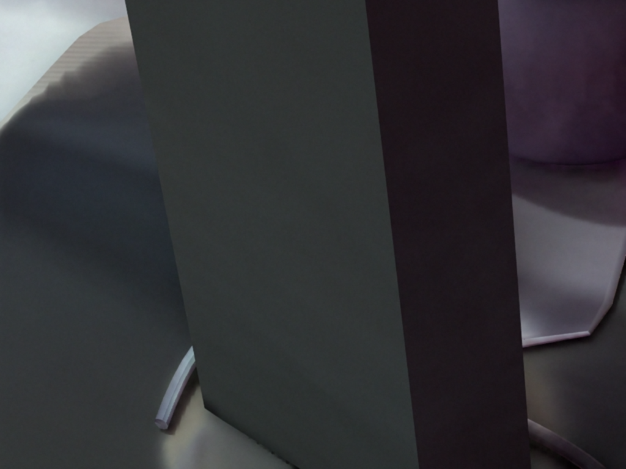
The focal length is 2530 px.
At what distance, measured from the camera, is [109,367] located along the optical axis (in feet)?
1.908

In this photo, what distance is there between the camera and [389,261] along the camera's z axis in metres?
0.483

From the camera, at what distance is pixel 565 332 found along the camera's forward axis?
1.911ft

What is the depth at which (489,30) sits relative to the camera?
1.504 feet

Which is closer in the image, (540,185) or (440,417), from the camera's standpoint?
(440,417)

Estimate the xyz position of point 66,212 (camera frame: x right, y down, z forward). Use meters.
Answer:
(-0.060, -0.005, 0.618)

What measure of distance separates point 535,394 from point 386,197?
117 mm

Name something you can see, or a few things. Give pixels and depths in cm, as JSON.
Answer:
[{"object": "dark curved tube", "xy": [546, 436], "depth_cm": 55.7}]

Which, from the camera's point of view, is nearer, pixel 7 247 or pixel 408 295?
pixel 408 295

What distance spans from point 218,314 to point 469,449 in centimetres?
6.2

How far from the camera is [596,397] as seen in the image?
1.876 feet

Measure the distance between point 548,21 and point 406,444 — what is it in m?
0.114

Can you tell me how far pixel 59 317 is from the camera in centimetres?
59.3

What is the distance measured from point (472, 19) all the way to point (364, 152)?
33 mm

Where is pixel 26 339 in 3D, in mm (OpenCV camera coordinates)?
(-67, 24, 588)

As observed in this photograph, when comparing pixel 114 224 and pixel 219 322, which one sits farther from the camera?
pixel 114 224

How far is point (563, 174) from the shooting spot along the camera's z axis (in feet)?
2.030

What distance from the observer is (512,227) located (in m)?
0.492
